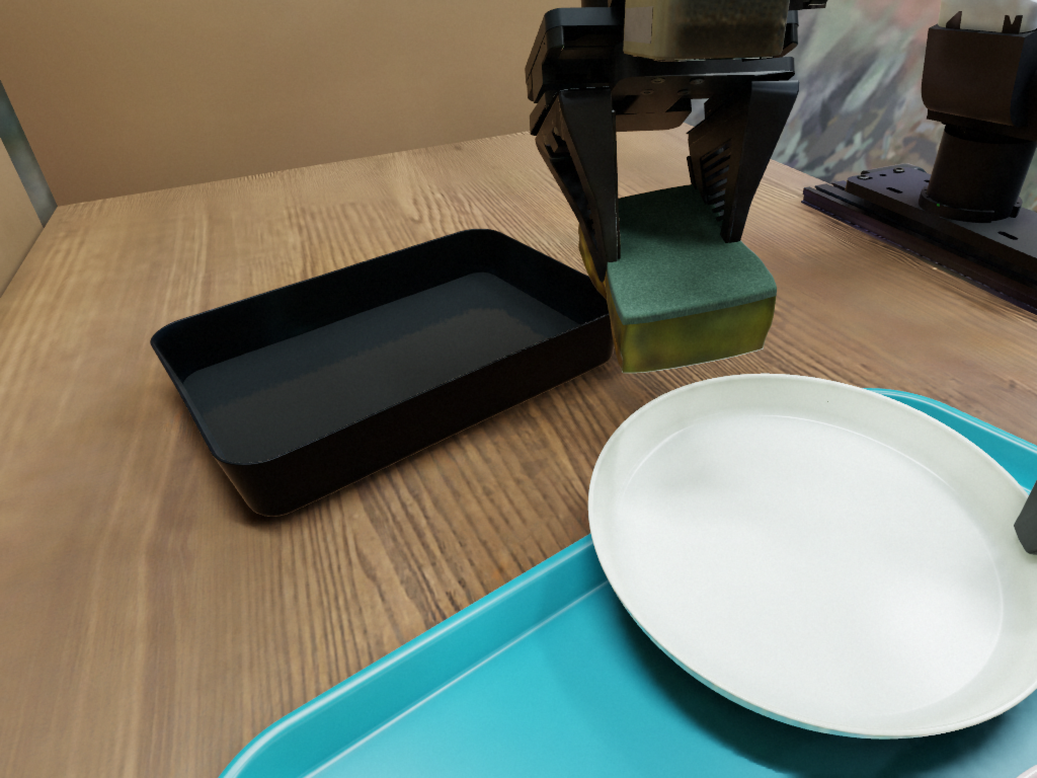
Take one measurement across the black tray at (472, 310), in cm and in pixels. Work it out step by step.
Real size ≈ 27.1 cm
Opposite edges: (200, 432), (559, 261)
Size in the image = √((559 - 200)² + (432 - 261)²) = 398 px
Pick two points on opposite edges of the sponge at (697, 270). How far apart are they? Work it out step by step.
Real size ≈ 6.5 cm
Opposite edges: (606, 302), (753, 251)
Size in the image = √((753 - 606)² + (302 - 251)²) = 156 px
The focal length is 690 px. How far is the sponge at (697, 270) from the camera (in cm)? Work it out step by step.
Depth = focal length · real size / size in the image = 690 · 6.5 / 156 = 28.8 cm
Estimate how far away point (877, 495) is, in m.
0.317
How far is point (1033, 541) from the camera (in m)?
0.271
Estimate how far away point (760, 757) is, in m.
0.245
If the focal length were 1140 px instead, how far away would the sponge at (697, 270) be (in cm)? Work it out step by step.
Depth = focal length · real size / size in the image = 1140 · 6.5 / 156 = 47.5 cm
